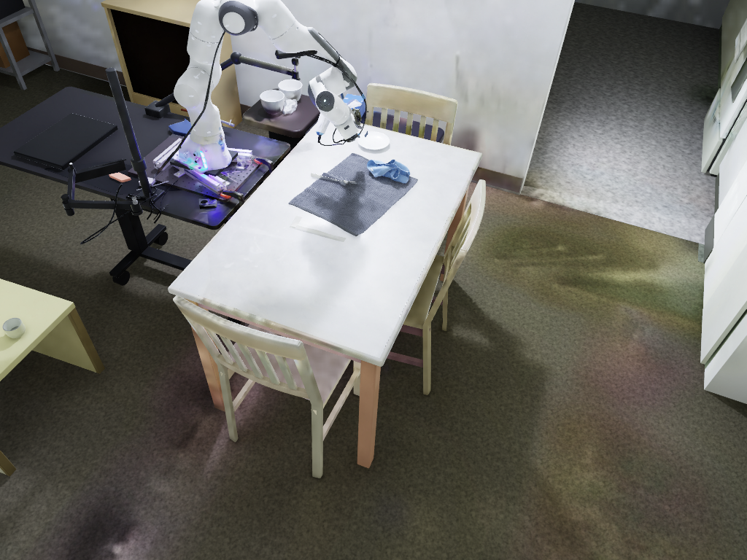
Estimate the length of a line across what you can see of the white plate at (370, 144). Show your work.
Physical size ≈ 13.8 cm
Edges: (357, 140), (389, 140)
Size in pixels = 389 − 357 = 32 px
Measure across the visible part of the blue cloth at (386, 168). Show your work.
Physical size ≈ 18.5 cm
Edges: (366, 164), (410, 173)
Size in pixels = √((410 − 366)² + (173 − 164)²) = 45 px
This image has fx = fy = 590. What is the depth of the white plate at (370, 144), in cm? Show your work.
Depth = focal length × physical size / size in pixels = 590 × 13.8 / 32 = 254.4 cm
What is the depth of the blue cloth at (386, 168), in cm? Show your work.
Depth = focal length × physical size / size in pixels = 590 × 18.5 / 45 = 242.6 cm
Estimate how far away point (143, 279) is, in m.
2.96
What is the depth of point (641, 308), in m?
2.95
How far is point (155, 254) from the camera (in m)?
2.94
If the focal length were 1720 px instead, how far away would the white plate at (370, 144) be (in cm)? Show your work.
Depth = focal length × physical size / size in pixels = 1720 × 13.8 / 32 = 741.8 cm
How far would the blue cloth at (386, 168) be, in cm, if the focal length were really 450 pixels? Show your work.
Depth = focal length × physical size / size in pixels = 450 × 18.5 / 45 = 185.0 cm
